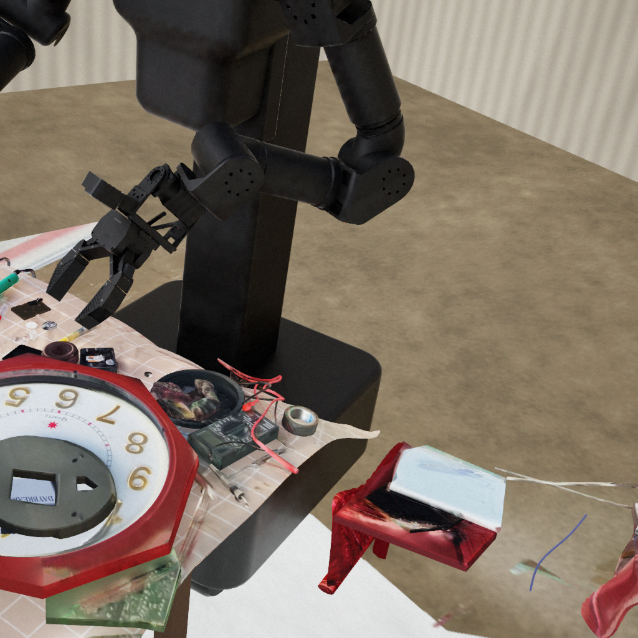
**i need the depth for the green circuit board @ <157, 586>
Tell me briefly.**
Estimated at 127 cm.

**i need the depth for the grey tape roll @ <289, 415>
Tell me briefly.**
Estimated at 162 cm.

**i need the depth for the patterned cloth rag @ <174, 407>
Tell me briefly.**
Estimated at 157 cm.

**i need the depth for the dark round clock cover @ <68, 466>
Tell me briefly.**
Estimated at 137 cm.

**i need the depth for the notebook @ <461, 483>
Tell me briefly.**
Estimated at 190 cm.

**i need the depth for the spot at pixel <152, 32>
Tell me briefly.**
Estimated at 159 cm.

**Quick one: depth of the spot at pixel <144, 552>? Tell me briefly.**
About 129 cm.

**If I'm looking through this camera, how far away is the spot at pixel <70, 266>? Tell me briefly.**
153 cm from the camera.

